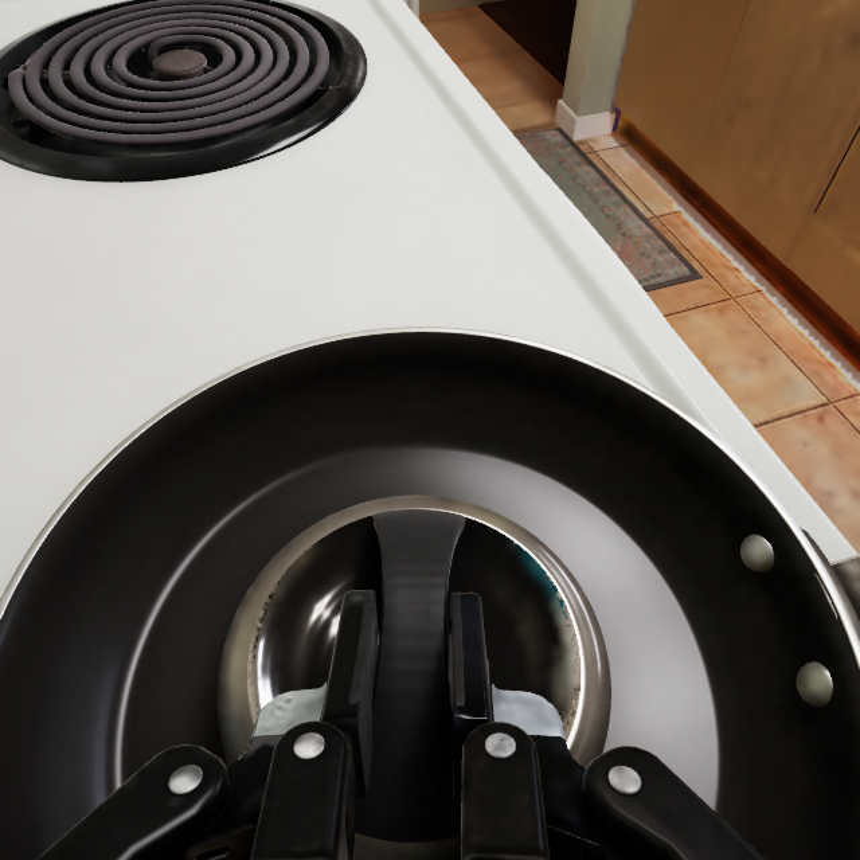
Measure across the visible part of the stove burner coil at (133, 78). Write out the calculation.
True size ~ 18.9 cm
Opposite edges: (12, 98), (327, 47)
Size in pixels = sqrt((327 - 12)**2 + (98 - 47)**2) = 319 px
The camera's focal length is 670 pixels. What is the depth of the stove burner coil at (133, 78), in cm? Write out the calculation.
Depth = focal length * true size / size in pixels = 670 * 18.9 / 319 = 39.7 cm
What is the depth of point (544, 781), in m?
0.108
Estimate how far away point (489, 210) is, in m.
0.339
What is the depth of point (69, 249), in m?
0.319
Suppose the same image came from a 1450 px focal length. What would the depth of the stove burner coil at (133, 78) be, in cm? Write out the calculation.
Depth = focal length * true size / size in pixels = 1450 * 18.9 / 319 = 85.9 cm
